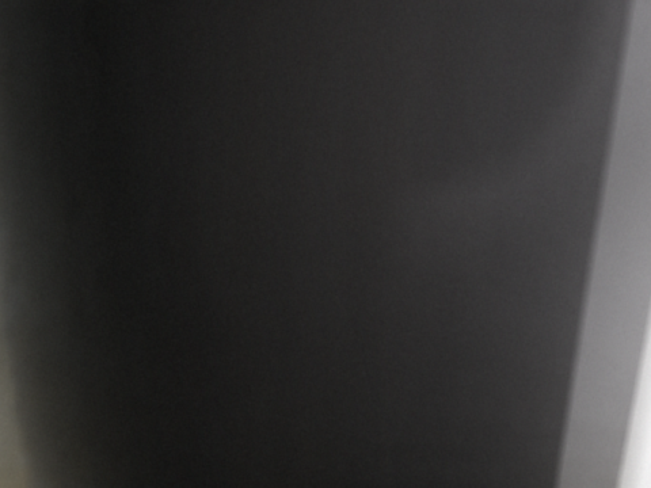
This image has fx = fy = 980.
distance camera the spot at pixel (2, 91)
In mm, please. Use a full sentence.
The camera is separated from the spot at pixel (2, 91) by 54 millimetres.
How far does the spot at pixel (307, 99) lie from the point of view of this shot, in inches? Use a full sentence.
The z-distance from the camera to the spot at pixel (307, 99) is 1.9 inches.
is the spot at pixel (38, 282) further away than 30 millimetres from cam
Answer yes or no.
Yes
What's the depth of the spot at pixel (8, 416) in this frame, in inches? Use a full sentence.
Measured from the camera, the spot at pixel (8, 416) is 2.6 inches away.
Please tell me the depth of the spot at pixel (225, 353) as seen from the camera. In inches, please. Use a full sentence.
The spot at pixel (225, 353) has a depth from the camera of 2.1 inches.
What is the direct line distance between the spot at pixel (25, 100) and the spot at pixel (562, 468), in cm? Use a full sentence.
Measured point to point, the spot at pixel (25, 100) and the spot at pixel (562, 468) are 4.1 centimetres apart.
